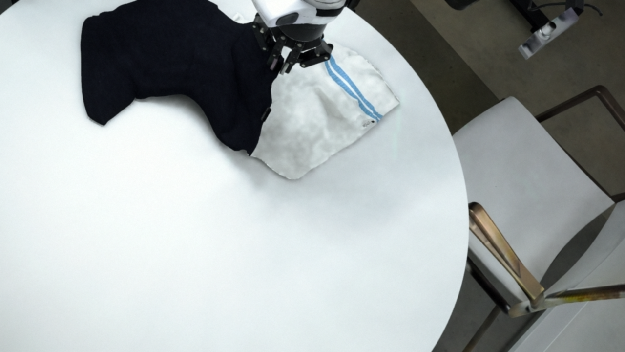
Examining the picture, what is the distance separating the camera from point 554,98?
2.44m

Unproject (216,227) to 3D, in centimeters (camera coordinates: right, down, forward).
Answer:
(-15.3, 8.2, 112.0)

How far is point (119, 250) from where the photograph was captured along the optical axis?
3.476 ft

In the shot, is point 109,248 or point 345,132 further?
point 345,132

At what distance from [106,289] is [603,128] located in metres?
1.96

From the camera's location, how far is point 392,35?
7.656ft

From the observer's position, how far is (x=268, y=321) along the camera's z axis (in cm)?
108.2

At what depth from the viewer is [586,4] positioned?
3.831ft

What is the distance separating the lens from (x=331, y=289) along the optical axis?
113.4cm

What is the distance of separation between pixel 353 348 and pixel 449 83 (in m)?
1.40

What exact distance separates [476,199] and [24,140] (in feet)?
3.33

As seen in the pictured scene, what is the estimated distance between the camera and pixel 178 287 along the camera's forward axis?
106.3cm

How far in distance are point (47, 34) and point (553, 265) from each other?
1611 millimetres

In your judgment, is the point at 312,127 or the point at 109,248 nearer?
the point at 109,248

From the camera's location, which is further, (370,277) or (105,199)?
(370,277)

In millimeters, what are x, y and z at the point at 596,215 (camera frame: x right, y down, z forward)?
(702, 98, 1742)

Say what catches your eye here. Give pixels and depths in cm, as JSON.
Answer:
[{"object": "black cloth", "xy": [113, 53], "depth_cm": 115.9}]

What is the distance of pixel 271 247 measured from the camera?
44.64 inches
